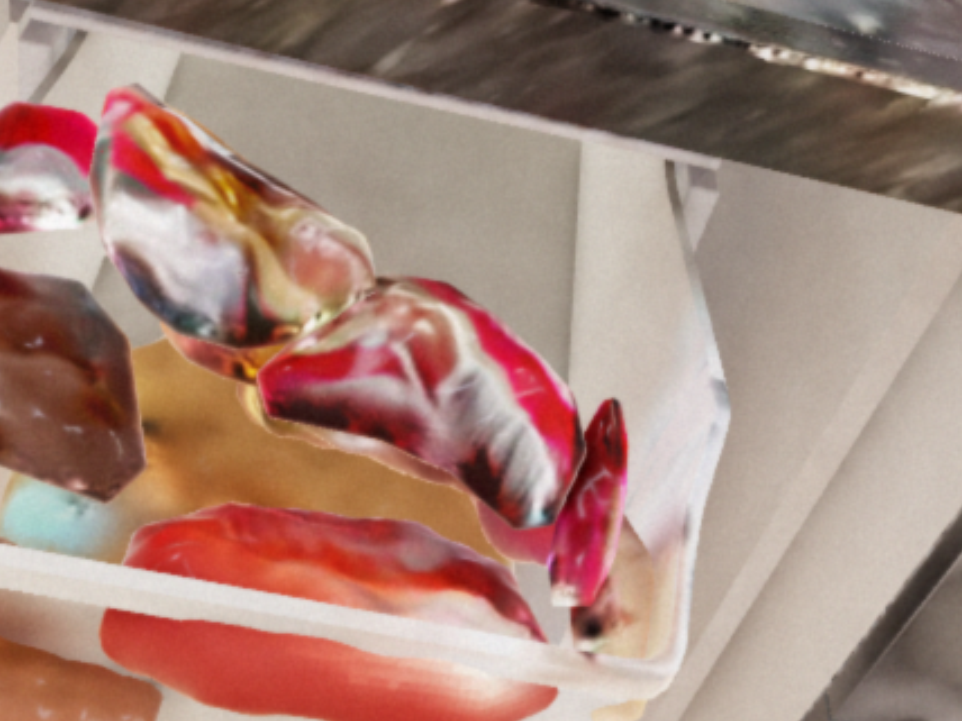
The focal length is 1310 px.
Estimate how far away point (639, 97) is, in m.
0.368
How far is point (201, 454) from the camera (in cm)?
46.3
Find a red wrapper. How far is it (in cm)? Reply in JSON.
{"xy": [358, 701], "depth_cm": 33.2}
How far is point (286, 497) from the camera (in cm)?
45.9
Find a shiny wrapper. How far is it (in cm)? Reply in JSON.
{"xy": [284, 281], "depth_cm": 33.1}
